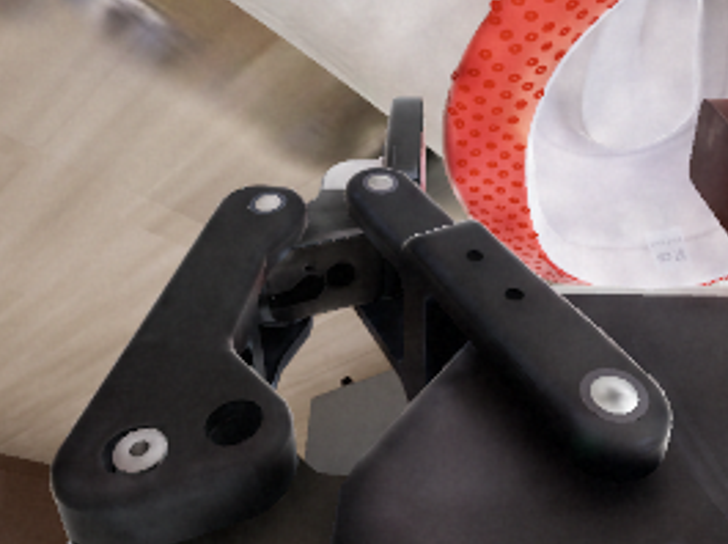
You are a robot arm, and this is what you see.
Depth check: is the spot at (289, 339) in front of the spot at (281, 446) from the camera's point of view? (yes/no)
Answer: No.
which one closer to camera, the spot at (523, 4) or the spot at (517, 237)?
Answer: The spot at (523, 4).
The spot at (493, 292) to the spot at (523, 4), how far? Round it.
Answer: Around 0.16 metres.
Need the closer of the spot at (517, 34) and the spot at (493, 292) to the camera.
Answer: The spot at (493, 292).
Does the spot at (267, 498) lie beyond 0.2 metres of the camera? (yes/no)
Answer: No.
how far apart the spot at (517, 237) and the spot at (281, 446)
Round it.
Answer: Around 0.27 metres.
